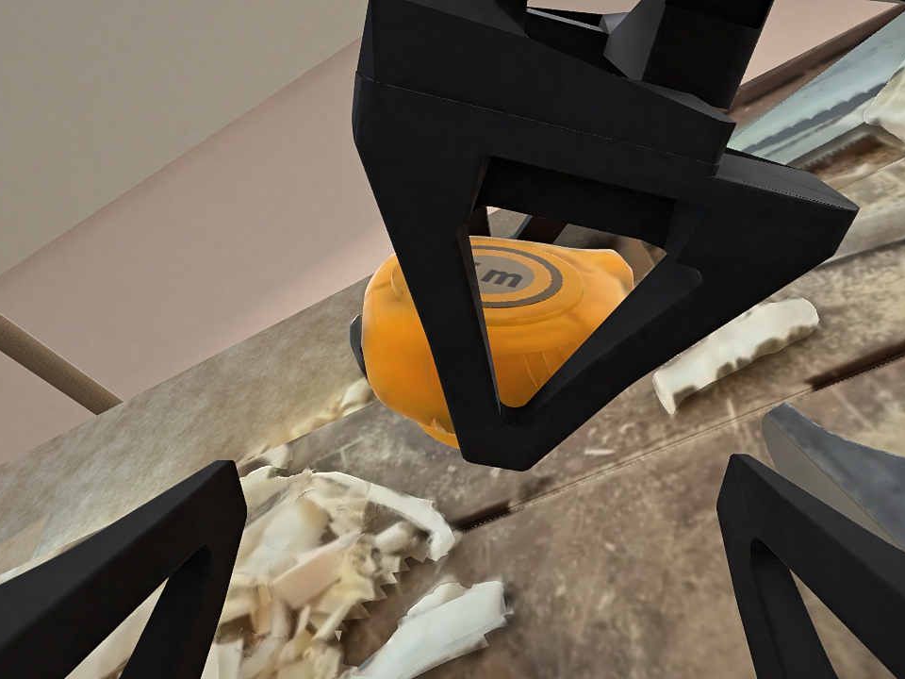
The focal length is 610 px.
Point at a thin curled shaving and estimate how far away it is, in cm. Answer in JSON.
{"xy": [402, 503], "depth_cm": 34.6}
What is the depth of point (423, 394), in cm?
12.5
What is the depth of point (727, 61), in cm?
11.3
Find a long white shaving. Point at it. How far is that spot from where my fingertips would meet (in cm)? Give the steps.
Where the fingertips would meet: at (482, 480), depth ≈ 11.3 cm
Long white shaving: at (402, 659), depth ≈ 28.4 cm
Ahead = object depth - fingertip depth = 28.4 - 11.3 = 17.1 cm
Right of the fingertips ≈ -4.3 cm
Down from the fingertips ≈ 12.3 cm
Straight-line distance = √(ahead² + right² + down²) = √(17.1² + (-4.3)² + 12.3²) = 21.5 cm
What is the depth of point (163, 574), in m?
0.087
